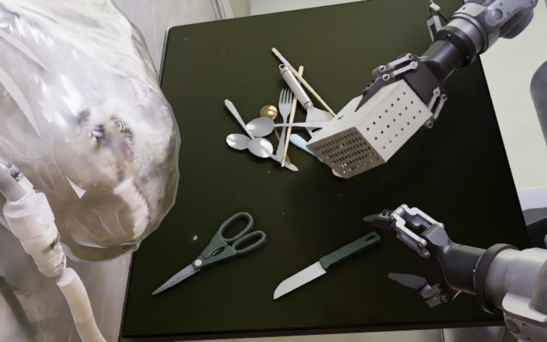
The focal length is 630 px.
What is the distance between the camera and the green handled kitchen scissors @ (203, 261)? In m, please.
Roughly 0.958 m from the viewpoint.
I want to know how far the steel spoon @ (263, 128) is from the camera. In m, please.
Roughly 1.109 m from the viewpoint.
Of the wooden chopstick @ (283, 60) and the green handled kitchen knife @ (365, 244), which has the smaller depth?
Closer: the green handled kitchen knife
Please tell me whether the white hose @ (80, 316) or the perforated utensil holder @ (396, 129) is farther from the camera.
The perforated utensil holder sits farther back.
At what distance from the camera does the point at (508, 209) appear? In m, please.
Around 0.936 m.
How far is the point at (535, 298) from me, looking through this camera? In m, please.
Roughly 0.585 m from the viewpoint.
